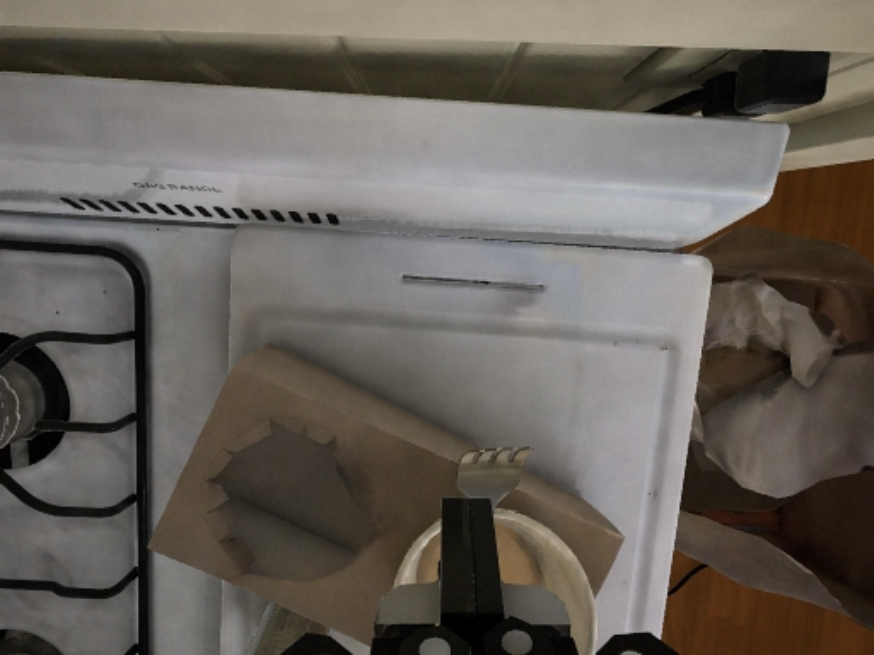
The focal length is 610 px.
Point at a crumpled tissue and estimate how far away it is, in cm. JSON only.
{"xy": [734, 306], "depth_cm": 59.4}
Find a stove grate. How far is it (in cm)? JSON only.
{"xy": [31, 502], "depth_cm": 39.0}
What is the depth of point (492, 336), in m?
0.366
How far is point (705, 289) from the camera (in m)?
0.363
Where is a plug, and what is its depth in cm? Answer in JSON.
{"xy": [796, 72], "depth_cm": 23.7}
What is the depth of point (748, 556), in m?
0.542
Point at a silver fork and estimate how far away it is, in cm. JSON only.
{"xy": [485, 481], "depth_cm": 25.2}
